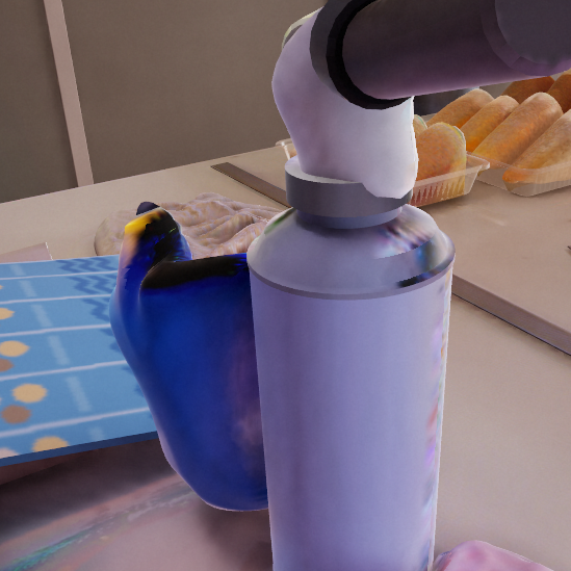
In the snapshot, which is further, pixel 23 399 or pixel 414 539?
pixel 23 399

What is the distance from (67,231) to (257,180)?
0.700ft

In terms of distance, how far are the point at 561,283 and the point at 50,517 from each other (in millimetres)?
396

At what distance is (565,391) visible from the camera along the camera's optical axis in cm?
44.6

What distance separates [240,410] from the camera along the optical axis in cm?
29.5

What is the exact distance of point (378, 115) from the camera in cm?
22.0

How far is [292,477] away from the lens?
0.894 ft

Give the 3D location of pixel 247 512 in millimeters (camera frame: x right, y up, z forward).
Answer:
(-19, -110, 366)

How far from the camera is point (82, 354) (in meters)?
0.429

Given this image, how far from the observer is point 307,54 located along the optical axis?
22.0 centimetres

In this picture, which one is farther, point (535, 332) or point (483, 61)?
point (535, 332)

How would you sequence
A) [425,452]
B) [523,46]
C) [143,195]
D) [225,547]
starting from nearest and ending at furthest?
[523,46], [425,452], [225,547], [143,195]

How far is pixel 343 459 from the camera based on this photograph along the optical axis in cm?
25.8

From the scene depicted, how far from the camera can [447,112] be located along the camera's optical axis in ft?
2.803

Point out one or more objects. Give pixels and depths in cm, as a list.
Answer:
- lavender gas can [363, 373]: 24.1 cm
- filled tray [476, 166]: 72.8 cm

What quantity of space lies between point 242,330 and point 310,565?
94mm

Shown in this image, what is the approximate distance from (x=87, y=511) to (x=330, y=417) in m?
0.179

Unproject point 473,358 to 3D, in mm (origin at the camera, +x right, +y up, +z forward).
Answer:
(118, -46, 483)
